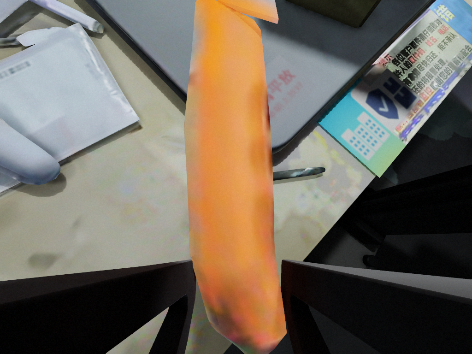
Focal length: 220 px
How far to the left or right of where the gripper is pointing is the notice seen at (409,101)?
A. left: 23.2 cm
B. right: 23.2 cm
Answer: B
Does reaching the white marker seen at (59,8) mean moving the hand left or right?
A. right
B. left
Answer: B
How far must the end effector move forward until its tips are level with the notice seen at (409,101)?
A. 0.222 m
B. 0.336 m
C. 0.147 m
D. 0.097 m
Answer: A
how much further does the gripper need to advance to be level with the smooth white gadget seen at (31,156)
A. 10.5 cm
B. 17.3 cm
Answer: A
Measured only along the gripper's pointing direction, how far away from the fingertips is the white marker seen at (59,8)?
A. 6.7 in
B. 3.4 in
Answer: A
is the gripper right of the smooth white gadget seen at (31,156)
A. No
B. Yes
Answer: B
